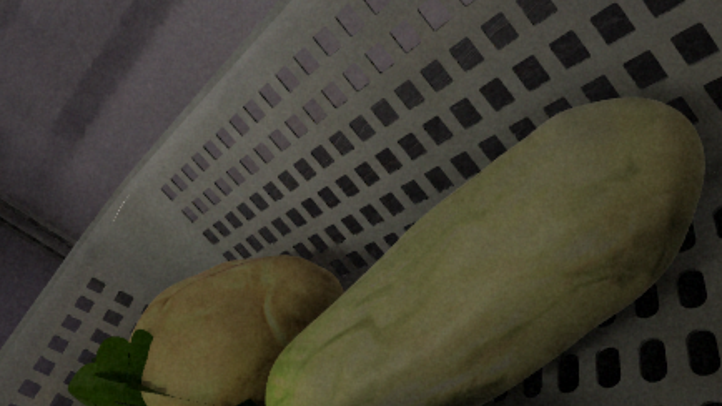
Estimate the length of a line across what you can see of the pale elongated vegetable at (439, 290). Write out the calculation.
Physical span ≈ 4.7 cm
Endpoints: (400, 238), (512, 387)
Apparent span = √((512 - 400)² + (387 - 238)²) = 186 px
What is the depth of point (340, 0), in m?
0.155
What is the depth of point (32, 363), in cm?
22.5
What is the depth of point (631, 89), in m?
0.131
